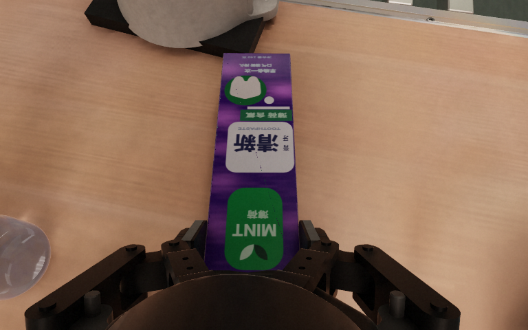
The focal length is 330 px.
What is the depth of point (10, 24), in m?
0.34
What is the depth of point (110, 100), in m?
0.30
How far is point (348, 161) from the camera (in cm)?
27.7
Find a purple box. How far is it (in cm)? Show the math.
Pixel: (255, 135)
Edges: (213, 161), (295, 163)
Span in pixels = sqrt((295 - 213)^2 + (163 - 161)^2) = 82 px
Actual span ≈ 5.5 cm
Depth = focal length * actual span / span in pixels = 330 * 5.5 / 82 = 22.1 cm
